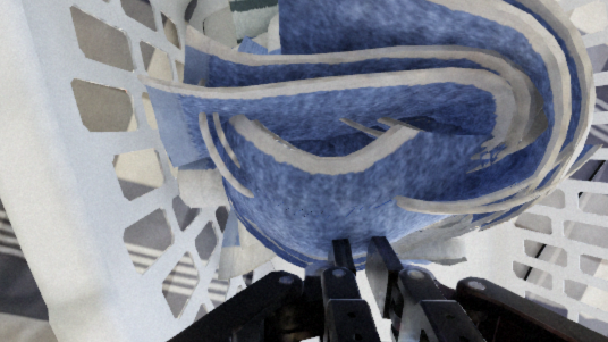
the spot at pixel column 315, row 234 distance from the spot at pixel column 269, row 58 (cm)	7.5
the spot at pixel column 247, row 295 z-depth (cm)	10.7
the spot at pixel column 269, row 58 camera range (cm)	13.1
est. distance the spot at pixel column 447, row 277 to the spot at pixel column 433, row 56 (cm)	39.8
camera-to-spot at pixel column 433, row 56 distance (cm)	12.7
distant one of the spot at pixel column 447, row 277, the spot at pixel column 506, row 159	spot at pixel column 447, row 277
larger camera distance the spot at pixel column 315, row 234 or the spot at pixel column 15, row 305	spot at pixel column 15, row 305
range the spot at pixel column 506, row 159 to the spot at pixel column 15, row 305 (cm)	41.5
